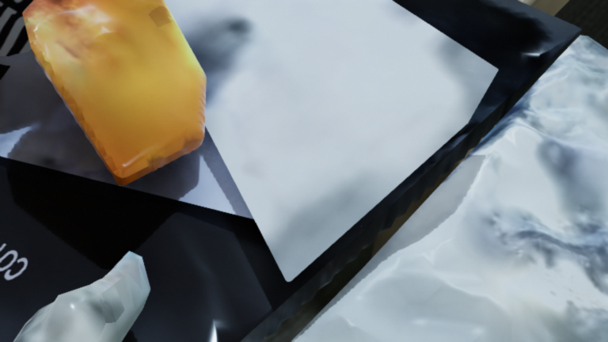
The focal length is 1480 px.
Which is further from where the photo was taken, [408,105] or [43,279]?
[408,105]

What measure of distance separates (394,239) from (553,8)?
179 mm

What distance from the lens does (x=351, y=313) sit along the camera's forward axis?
427mm

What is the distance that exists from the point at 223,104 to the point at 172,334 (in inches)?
3.26

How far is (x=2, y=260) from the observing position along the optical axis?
1.411 feet

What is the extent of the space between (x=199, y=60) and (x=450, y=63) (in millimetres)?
81

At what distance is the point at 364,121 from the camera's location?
454 millimetres

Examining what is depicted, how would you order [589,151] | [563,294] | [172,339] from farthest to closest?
[589,151] → [563,294] → [172,339]

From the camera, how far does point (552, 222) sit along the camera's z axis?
0.47 meters

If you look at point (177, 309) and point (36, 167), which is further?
point (36, 167)

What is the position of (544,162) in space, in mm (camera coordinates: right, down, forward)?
(78, -3, 479)

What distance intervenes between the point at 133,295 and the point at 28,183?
0.236 feet

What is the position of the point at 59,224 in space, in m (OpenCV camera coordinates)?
(-0.073, 0.016, 0.441)

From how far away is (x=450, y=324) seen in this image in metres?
0.43

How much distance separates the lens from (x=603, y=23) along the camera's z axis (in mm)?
1733

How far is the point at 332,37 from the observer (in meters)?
0.48

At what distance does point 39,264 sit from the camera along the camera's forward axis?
43.1cm

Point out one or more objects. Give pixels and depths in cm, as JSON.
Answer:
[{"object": "orange chunk", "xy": [112, 55], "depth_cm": 44.2}]
